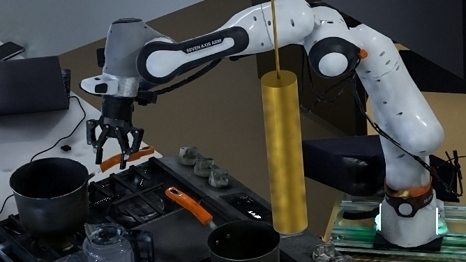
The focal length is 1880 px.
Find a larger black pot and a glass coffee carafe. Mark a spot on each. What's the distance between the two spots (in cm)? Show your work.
Larger black pot: at (61, 182), depth ≈ 466.7 cm
Glass coffee carafe: at (114, 242), depth ≈ 436.1 cm
Difference across the image ≈ 20.4 cm
Depth difference = 466.7 − 436.1 = 30.6 cm
Total distance = √(difference across the image² + depth difference²) = √(20.4² + 30.6²) = 36.8 cm
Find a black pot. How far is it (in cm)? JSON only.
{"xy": [257, 253], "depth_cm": 439.2}
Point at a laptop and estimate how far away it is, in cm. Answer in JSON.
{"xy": [36, 79], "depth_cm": 505.3}
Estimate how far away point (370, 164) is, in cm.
487.9
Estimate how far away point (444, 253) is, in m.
4.724
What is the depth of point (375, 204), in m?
4.935
